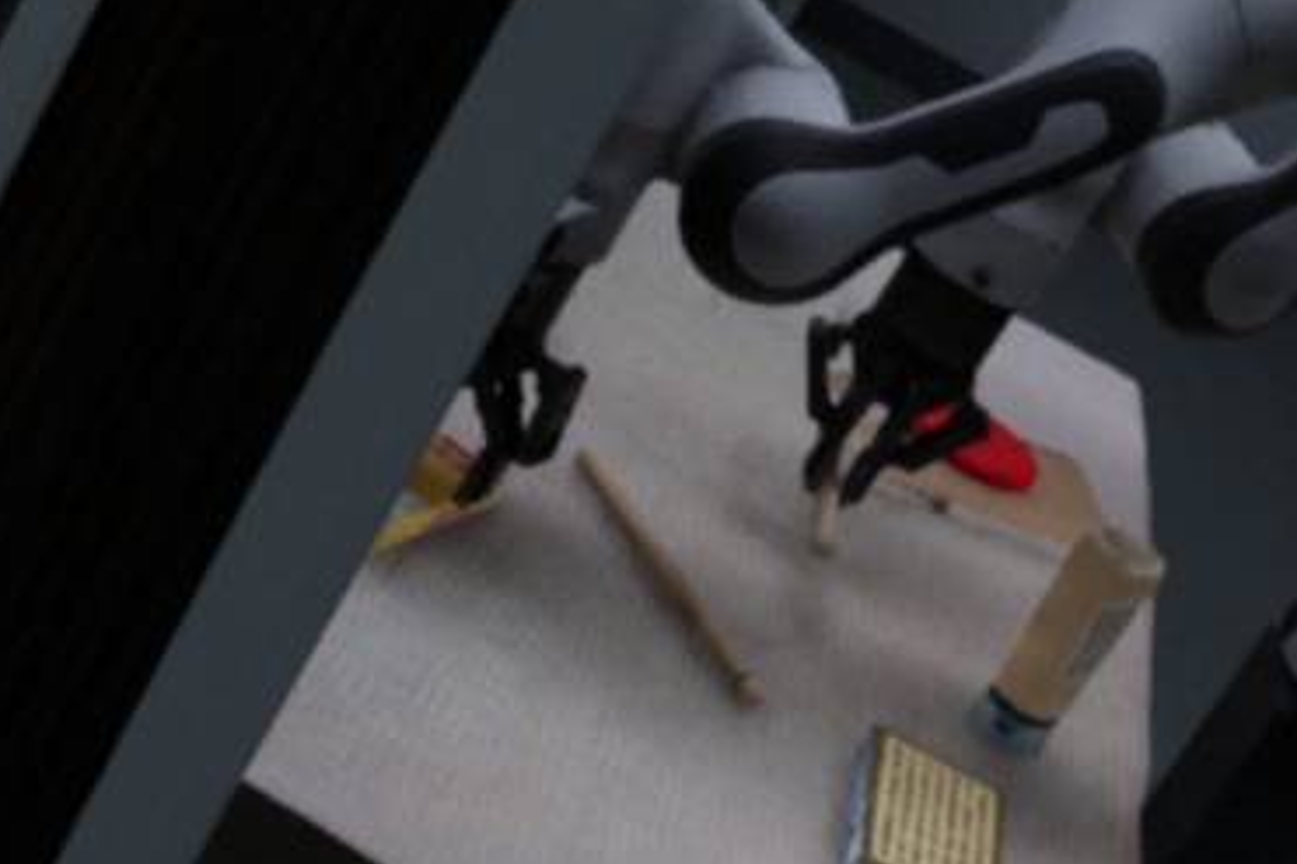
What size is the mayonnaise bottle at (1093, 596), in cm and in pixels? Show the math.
True span ≈ 12.7 cm
Edges: (1013, 708), (1138, 535)
Apparent span = √((1138 - 1013)² + (708 - 535)²) = 213 px
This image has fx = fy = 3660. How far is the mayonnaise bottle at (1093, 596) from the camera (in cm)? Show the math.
Depth = focal length · true span / apparent span = 3660 · 12.7 / 213 = 218.2 cm
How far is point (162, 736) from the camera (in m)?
1.303
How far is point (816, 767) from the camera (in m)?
2.063
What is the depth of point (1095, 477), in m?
2.669
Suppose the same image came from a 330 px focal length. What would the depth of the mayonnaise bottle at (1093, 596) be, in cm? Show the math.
Depth = focal length · true span / apparent span = 330 · 12.7 / 213 = 19.7 cm
